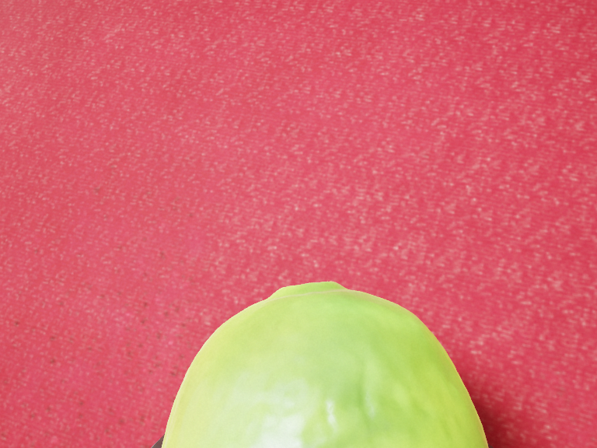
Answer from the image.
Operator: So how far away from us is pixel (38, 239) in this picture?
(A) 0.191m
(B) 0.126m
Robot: (A)
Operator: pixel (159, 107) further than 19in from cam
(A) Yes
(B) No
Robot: (B)
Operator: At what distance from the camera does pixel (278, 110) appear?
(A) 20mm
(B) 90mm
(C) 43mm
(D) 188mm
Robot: (D)
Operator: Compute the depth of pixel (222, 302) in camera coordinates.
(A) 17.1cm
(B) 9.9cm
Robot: (A)
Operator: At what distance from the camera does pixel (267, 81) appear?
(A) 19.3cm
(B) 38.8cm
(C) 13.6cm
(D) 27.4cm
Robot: (A)
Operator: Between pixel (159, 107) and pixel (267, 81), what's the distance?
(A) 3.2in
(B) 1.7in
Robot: (B)
